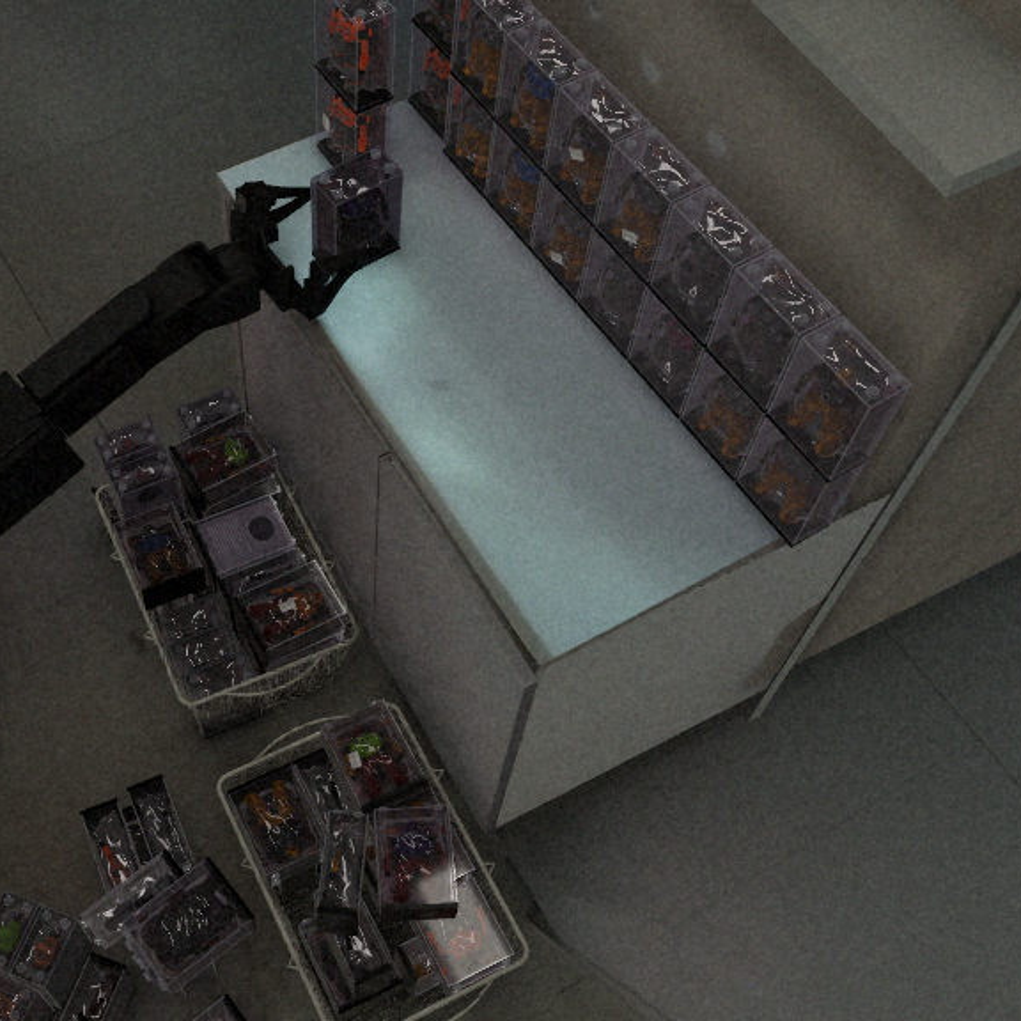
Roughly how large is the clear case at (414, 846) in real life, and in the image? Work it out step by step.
Actual span ≈ 12.3 cm
Endpoints: (412, 806), (419, 919)
Apparent span = √((419 - 412)² + (919 - 806)²) = 113 px
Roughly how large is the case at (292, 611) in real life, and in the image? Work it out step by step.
Actual span ≈ 12.0 cm
Endpoints: (246, 634), (333, 592)
Apparent span = √((333 - 246)² + (634 - 592)²) = 97 px
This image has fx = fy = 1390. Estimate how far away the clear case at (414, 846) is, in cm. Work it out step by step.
Distance = focal length · actual span / apparent span = 1390 · 12.3 / 113 = 151.3 cm
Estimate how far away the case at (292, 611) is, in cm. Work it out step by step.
Distance = focal length · actual span / apparent span = 1390 · 12.0 / 97 = 172.0 cm
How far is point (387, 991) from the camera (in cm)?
164.3
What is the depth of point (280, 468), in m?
1.902
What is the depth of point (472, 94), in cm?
146.7
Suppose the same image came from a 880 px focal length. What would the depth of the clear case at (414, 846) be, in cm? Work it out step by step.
Distance = focal length · actual span / apparent span = 880 · 12.3 / 113 = 95.8 cm
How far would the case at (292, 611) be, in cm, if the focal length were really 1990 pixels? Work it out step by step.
Distance = focal length · actual span / apparent span = 1990 · 12.0 / 97 = 246.2 cm
